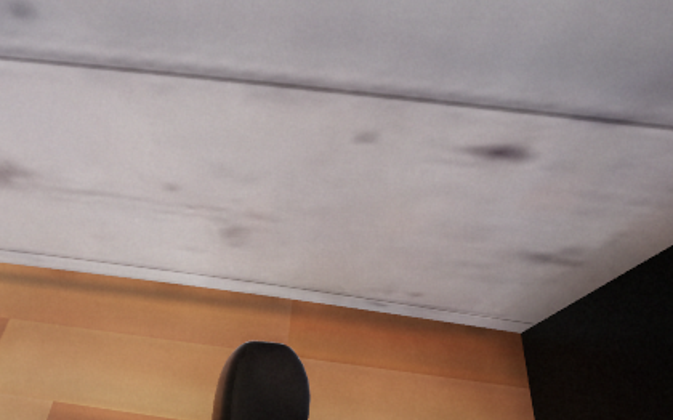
Operator: Depth estimate for the spot at <236, 398>, please. (in inches) No need to be exact.
Robot: As far as I can tell, the spot at <236, 398> is 3 inches from the camera.
Operator: Can you estimate how far the spot at <358, 347> is from the spot at <236, 398>? (in inches) No need to be exact.
Robot: Taking depth into account, the spot at <236, 398> and the spot at <358, 347> are 4 inches apart.
Operator: How far away does the spot at <178, 404> sit from the point where this was shot? (in inches) No need to be exact.
Robot: Relative to the camera, the spot at <178, 404> sits at a depth of 6 inches.
Operator: Which lies at a shorter distance from the camera: the spot at <180, 238> or the spot at <358, 347>?
Robot: For the spot at <180, 238> versus the spot at <358, 347>, closer to the camera is the spot at <180, 238>.
Operator: What distance is the spot at <103, 222> from the camera at? (in inches) No need to be exact.
Robot: From the lens, the spot at <103, 222> is about 6 inches away.
Operator: Give me the range from the camera to the spot at <617, 0>. (in inches) No need to be exact.
Robot: The range from the camera to the spot at <617, 0> is 3 inches.
